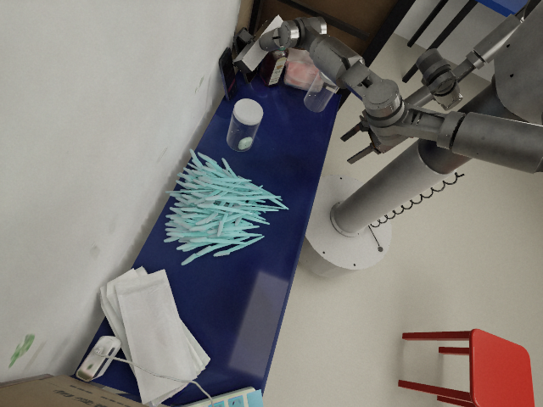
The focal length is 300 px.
point (x=146, y=400) / the white sleeve seen at (x=147, y=315) distance ... 157 mm
point (x=232, y=206) / point (x=380, y=281) distance ... 1241 mm
point (x=179, y=8) / point (x=236, y=273) distance ... 587 mm
point (x=368, y=397) / point (x=452, y=291) distance ... 840 mm
camera range to point (x=452, y=291) ... 1847 mm
